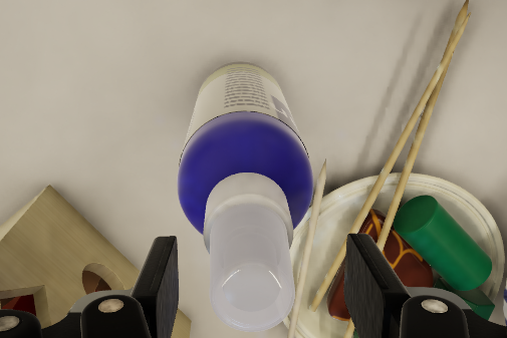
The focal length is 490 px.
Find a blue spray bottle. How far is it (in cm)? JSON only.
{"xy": [257, 162], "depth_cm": 15.1}
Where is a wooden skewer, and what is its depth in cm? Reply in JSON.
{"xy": [392, 215], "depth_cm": 28.4}
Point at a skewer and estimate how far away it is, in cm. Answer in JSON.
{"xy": [423, 99], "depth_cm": 25.7}
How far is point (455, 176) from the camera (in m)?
0.30
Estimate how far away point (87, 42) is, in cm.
26.7
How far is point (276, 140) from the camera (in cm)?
15.7
